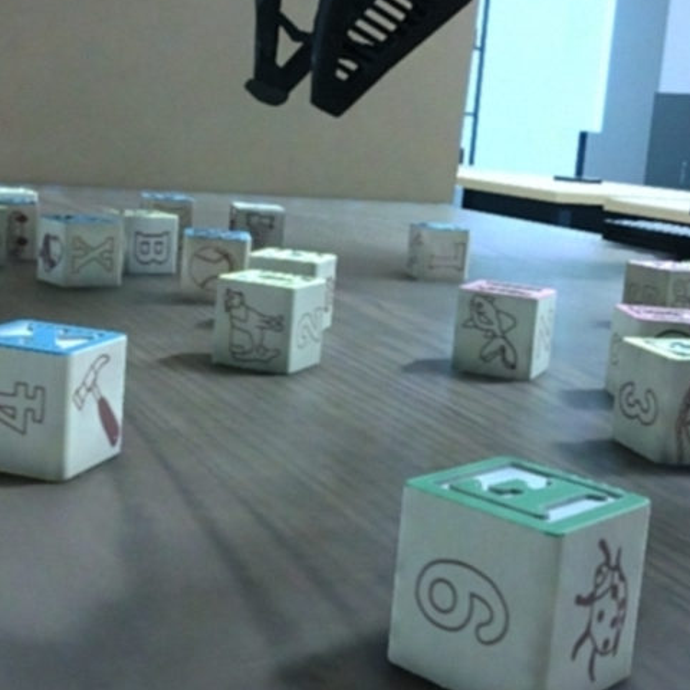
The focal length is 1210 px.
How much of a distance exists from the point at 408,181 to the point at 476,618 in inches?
47.64

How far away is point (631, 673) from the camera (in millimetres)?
204

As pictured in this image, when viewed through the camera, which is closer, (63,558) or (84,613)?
(84,613)

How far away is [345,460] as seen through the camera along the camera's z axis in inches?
12.39

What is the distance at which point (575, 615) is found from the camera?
0.603ft

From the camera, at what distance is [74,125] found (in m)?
1.174

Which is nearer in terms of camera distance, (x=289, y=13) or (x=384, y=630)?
(x=384, y=630)

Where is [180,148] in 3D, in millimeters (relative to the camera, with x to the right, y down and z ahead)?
(-169, -201, 1233)

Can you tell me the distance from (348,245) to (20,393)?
59.5 centimetres

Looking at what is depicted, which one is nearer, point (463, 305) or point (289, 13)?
point (463, 305)

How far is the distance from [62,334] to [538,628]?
155 mm

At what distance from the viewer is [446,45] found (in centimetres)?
134.9

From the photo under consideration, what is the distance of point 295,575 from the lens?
0.234 meters

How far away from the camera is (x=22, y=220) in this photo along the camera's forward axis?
24.93 inches

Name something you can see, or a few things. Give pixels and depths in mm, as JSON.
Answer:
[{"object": "block", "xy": [679, 414], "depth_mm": 333}]

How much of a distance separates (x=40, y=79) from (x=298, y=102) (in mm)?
276

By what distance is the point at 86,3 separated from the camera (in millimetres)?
1148

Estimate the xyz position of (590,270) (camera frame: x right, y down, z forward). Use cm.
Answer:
(16.6, -5.0, 82.3)
